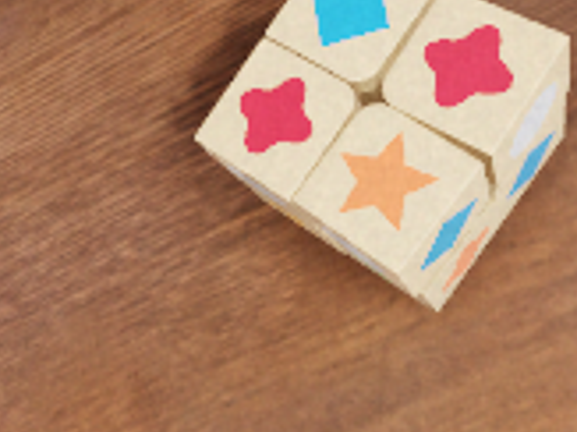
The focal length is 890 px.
[request] Work out how far point column 529, row 260 is from the wooden puzzle cube at pixel column 415, row 122. Use a full sentence.
[reply] The straight-line distance between point column 529, row 260 and the wooden puzzle cube at pixel column 415, row 122 is 55 millimeters.
[request] How far is point column 419, row 5 from me, looking through this camera? Use a full sentence.
[reply] The distance from the camera to point column 419, row 5 is 168 millimeters.
[request] Which would the camera see as farther away: point column 270, row 239 or the wooden puzzle cube at pixel column 415, row 122? Use a full sentence.
[reply] Looking at point column 270, row 239 and the wooden puzzle cube at pixel column 415, row 122, the one further back is point column 270, row 239.
[request] Point column 394, row 175 or point column 529, row 260, farther from camera? Use a full sentence.
[reply] Between point column 394, row 175 and point column 529, row 260, the greater distance from the camera belongs to point column 529, row 260.
[request] does point column 267, row 306 sit closer to the lens than point column 355, row 47 does
Yes or no?
[reply] no
